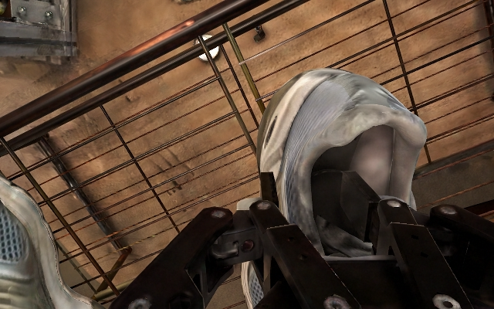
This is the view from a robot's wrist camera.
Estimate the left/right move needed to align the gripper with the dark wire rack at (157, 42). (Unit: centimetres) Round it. Left 10cm.
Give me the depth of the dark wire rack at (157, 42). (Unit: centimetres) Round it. 22cm.
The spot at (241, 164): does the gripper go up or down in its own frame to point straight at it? Down.
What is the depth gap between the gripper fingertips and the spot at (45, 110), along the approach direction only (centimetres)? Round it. 8cm.
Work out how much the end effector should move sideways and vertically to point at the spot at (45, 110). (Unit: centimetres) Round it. Left 19cm; up 3cm.
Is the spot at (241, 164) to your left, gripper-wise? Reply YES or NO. YES.
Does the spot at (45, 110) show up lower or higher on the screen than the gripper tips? Higher.
